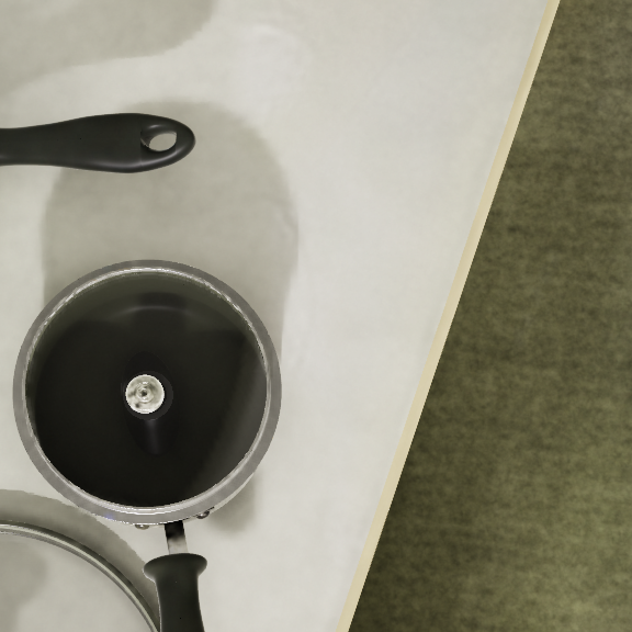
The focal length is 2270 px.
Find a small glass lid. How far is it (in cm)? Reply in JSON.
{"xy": [196, 402], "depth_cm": 130.0}
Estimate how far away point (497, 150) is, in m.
1.383
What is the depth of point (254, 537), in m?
1.339
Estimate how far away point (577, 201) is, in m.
1.836
